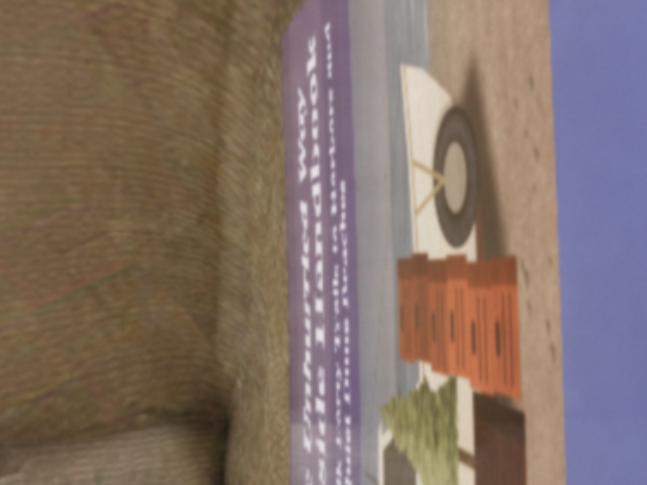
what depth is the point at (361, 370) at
18.8 cm
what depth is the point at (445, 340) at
13.8 cm
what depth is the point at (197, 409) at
48.3 cm
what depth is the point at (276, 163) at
31.5 cm
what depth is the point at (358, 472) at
19.2 cm
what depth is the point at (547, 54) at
10.2 cm
